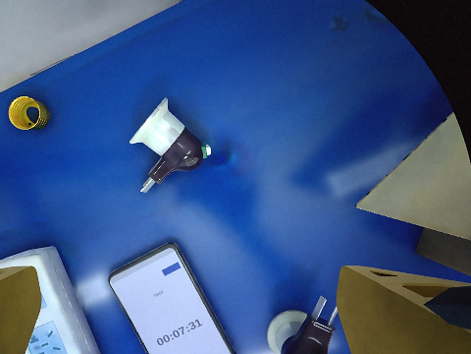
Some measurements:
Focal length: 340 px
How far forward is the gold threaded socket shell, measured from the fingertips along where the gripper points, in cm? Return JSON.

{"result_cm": 22.7}

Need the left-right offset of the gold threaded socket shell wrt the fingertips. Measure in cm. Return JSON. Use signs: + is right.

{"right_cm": -16.4}

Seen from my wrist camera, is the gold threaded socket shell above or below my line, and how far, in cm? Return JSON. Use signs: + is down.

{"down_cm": -0.5}

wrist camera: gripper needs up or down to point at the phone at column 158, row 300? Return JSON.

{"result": "down"}

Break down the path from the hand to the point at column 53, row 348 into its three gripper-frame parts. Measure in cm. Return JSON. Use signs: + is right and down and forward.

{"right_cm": -12.3, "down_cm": 17.9, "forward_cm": 14.3}

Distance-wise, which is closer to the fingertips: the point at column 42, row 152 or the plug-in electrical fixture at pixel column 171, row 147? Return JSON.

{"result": "plug-in electrical fixture at pixel column 171, row 147"}

